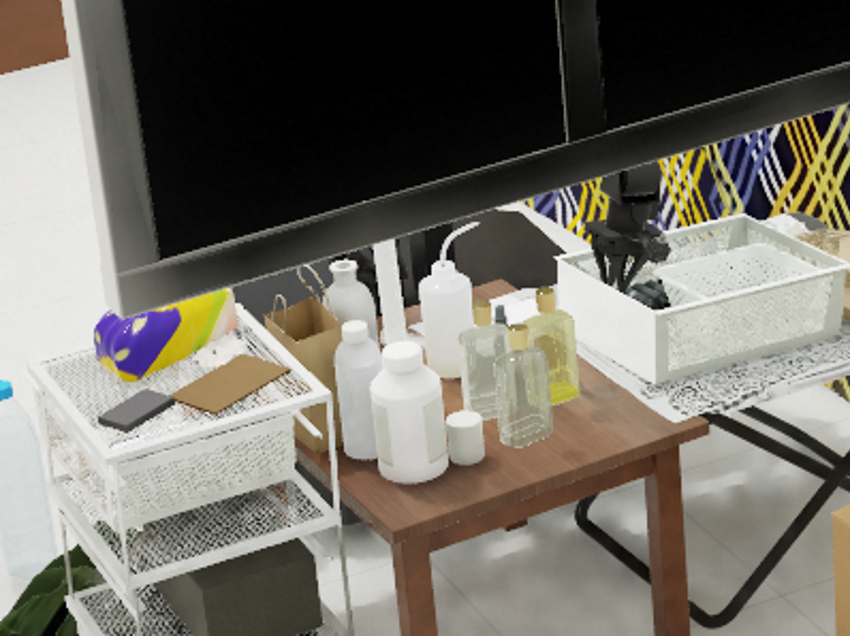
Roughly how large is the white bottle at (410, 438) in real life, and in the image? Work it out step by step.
Real span ≈ 15.7 cm
Opposite edges: (403, 371), (416, 482)
Span in the image = √((416 − 403)² + (482 − 371)²) = 112 px
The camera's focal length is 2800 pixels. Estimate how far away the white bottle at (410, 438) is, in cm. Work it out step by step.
Depth = focal length × real span / span in the image = 2800 × 15.7 / 112 = 392.5 cm
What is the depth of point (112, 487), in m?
3.619
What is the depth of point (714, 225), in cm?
428.3
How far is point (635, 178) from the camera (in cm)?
401.4
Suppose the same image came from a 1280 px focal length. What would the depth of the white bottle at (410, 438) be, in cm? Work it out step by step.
Depth = focal length × real span / span in the image = 1280 × 15.7 / 112 = 179.4 cm
